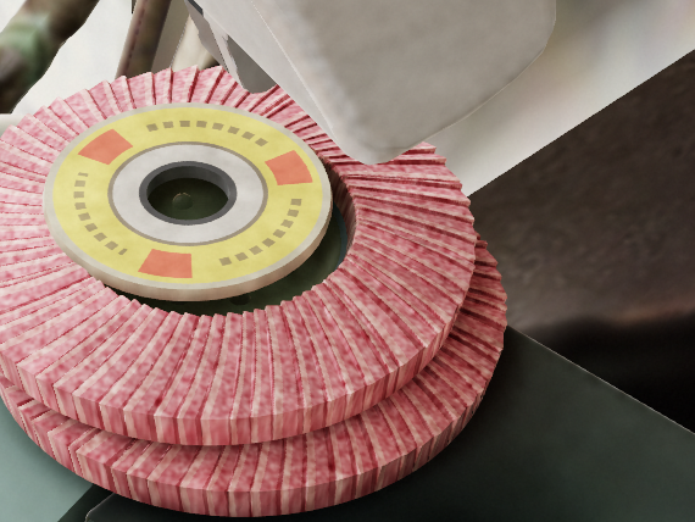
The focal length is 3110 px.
<question>I want to know how far the small yellow disc at (94,184) is from the camera. Measure in m. Use a full sentence.</question>
<answer>The z-distance from the camera to the small yellow disc at (94,184) is 0.601 m.</answer>
<question>Let me know the depth of the point at (190,160). Measure in m. Use a full sentence.</question>
<answer>The z-distance from the camera to the point at (190,160) is 0.607 m.</answer>
<question>Which is at a greater distance from the camera, the point at (505,242) or the point at (22,483)? Use a full sentence.</question>
<answer>In terms of distance to the camera, between the point at (505,242) and the point at (22,483) the larger belongs to the point at (505,242).</answer>
<question>Please estimate how far the small yellow disc at (94,184) lies from the point at (190,160). Measure in m. Use a full sentence.</question>
<answer>From the small yellow disc at (94,184) to the point at (190,160) it is 0.020 m.</answer>
<question>Is the point at (351,516) or the point at (652,348) the nearer one? Use a full sentence.</question>
<answer>The point at (351,516) and the point at (652,348) differ in depth, and the closer of them is the point at (351,516).</answer>
<question>the depth at the point at (290,409) in m? Use a full sentence.</question>
<answer>By my estimate, the point at (290,409) is 0.565 m from the camera.</answer>
<question>Distance of the point at (287,353) from the lens in m? Use a full sentence.</question>
<answer>Along the camera's viewing axis, the point at (287,353) is 0.573 m out.</answer>
